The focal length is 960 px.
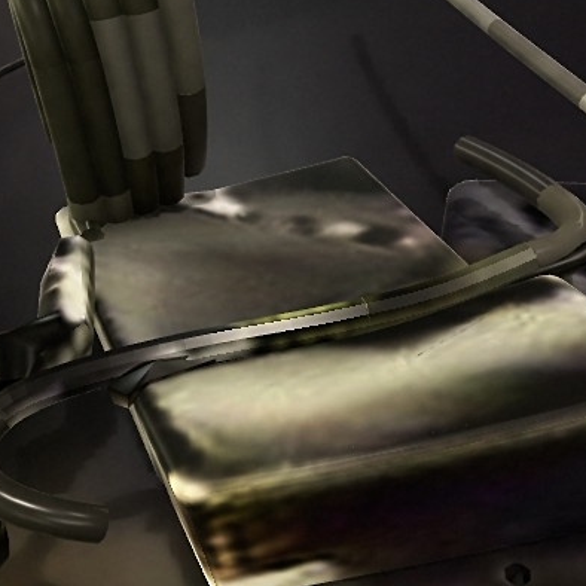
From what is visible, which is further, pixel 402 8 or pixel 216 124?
pixel 402 8

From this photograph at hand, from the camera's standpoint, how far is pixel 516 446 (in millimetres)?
177

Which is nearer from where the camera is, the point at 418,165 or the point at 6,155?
the point at 418,165

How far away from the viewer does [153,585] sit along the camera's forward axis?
22.4 cm

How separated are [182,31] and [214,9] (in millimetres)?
270

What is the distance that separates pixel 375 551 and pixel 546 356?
0.05 metres

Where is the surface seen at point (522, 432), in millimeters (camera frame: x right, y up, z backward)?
(41, -25, -175)

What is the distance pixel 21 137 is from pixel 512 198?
22.1cm

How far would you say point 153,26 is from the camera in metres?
0.23

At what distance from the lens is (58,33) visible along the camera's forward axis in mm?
230

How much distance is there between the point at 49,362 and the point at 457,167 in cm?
17.9

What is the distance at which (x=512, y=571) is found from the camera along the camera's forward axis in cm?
20.5

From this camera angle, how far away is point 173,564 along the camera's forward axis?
0.748 feet

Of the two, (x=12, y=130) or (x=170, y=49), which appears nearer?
(x=170, y=49)

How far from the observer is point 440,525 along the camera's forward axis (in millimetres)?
194

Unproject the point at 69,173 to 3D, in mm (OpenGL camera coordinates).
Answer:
(-59, 31, -250)

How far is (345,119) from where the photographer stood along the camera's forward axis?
38.2cm
